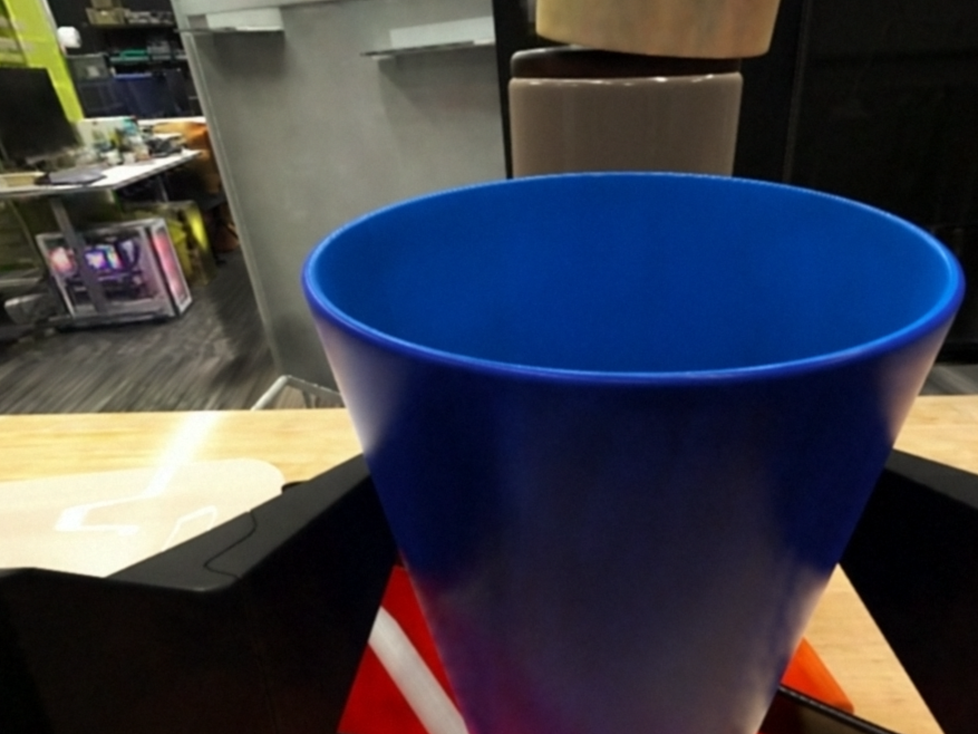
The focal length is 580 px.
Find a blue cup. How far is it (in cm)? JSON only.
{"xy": [755, 350], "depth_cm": 11.2}
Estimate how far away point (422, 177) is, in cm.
134.4
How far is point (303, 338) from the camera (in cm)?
187.6
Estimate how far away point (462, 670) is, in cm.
8.4
